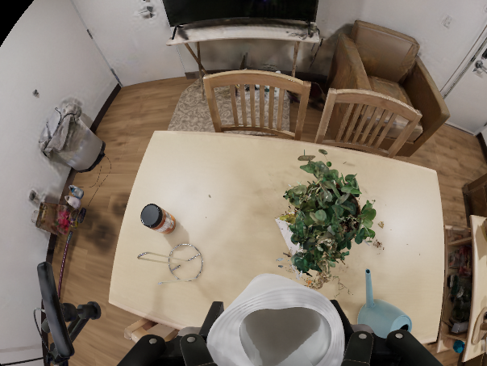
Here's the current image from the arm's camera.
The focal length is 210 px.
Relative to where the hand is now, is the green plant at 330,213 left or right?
right
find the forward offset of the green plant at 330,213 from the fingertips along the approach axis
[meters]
0.402 meters
